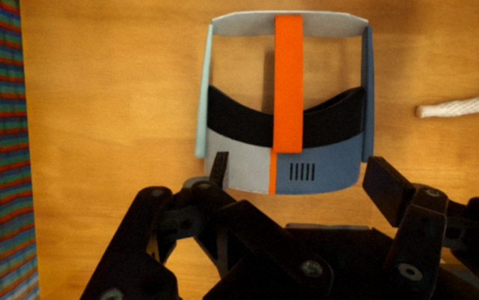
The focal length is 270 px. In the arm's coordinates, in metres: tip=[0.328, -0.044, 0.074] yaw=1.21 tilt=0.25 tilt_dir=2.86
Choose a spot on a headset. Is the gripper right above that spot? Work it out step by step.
Headset: pixel (297, 142)
Going straight down, the gripper lands at: (281, 145)
Error right in the picture ~ 0.014 m
Error up in the picture ~ 0.003 m
Picture right, in the arm's axes = (cos(yaw), sin(yaw)) = (cos(1.21), sin(1.21)) = (0.353, 0.936)
Picture up, in the arm's axes = (-sin(yaw), cos(yaw)) = (-0.936, 0.353)
Move = error right * picture right + error up * picture up = 0.014 * (0.353, 0.936) + 0.003 * (-0.936, 0.353) = (0.002, 0.014) m
New position = tip + move = (0.328, -0.044) + (0.002, 0.014) = (0.330, -0.030) m
Length of the move = sqrt(0.002**2 + 0.014**2) = 0.014 m
Lined up (within 0.02 m)? 0.014 < 0.02, so yes
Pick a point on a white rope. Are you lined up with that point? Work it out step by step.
White rope: pixel (461, 109)
Going straight down, the gripper lands at: (281, 145)
Error right in the picture ~ 0.210 m
Error up in the picture ~ 0.036 m
Picture right, in the arm's axes = (cos(yaw), sin(yaw)) = (cos(1.21), sin(1.21)) = (0.353, 0.936)
Picture up, in the arm's axes = (-sin(yaw), cos(yaw)) = (-0.936, 0.353)
Move = error right * picture right + error up * picture up = 0.210 * (0.353, 0.936) + 0.036 * (-0.936, 0.353) = (0.040, 0.209) m
New position = tip + move = (0.328, -0.044) + (0.040, 0.209) = (0.368, 0.165) m
Length of the move = sqrt(0.040**2 + 0.209**2) = 0.213 m
Lined up (within 0.02 m)? 0.213 >= 0.02, so no
